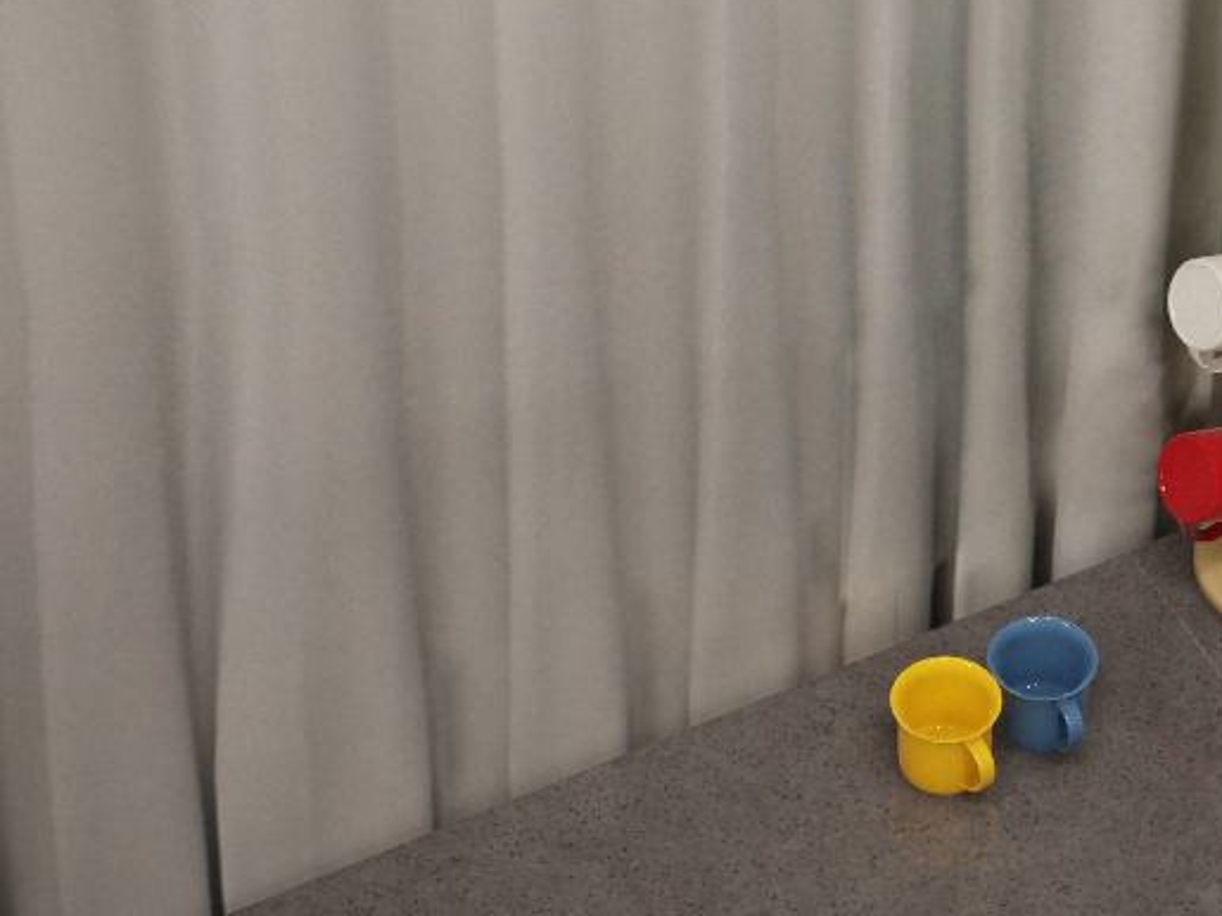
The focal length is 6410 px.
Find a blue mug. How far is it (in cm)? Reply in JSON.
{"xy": [1045, 646], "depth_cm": 445.2}
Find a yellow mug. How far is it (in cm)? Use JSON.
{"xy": [947, 715], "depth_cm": 444.6}
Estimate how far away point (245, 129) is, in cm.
387.5
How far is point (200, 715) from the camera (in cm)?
422.1
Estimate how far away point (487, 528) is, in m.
4.240
